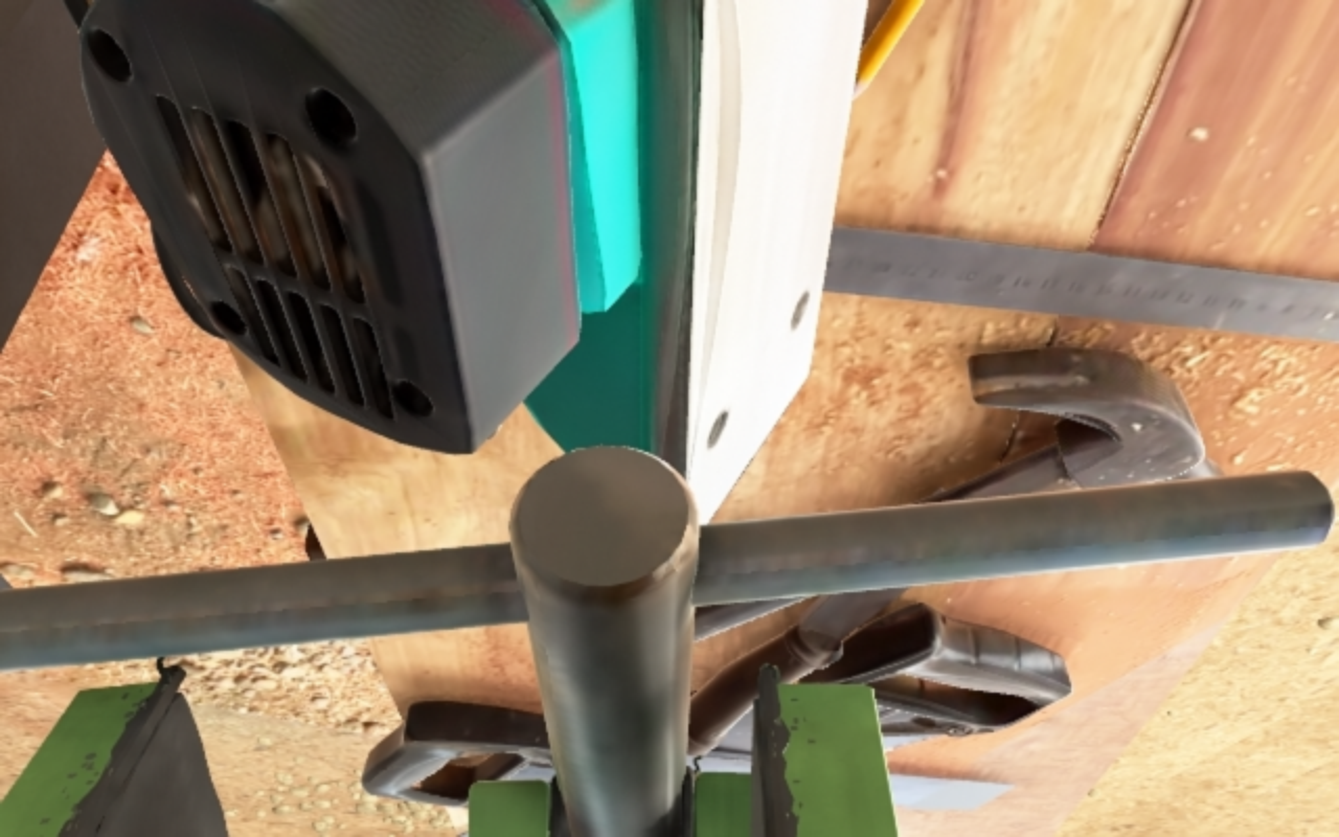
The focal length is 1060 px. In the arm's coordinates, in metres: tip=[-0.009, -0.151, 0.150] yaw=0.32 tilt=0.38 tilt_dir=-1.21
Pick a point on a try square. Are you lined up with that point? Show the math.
Try square: pixel (1103, 285)
Going straight down, the gripper lands at: (554, 82)
Offset right in the image ~ 0.170 m
Offset up in the image ~ -0.173 m
Image right, in the arm's axes = (cos(yaw), sin(yaw)) = (cos(0.32), sin(0.32)) = (0.949, 0.315)
Image up, in the arm's axes = (-sin(yaw), cos(yaw)) = (-0.315, 0.949)
Move = offset right * image right + offset up * image up = 0.170 * (0.949, 0.315) + (-0.173) * (-0.315, 0.949) = (0.216, -0.111) m
New position = tip + move = (-0.009, -0.151) + (0.216, -0.111) = (0.207, -0.262) m
Distance to move = sqrt(0.216**2 + (-0.111)**2) = 0.243 m
Lined up (within 0.02 m)? 0.243 >= 0.02, so no
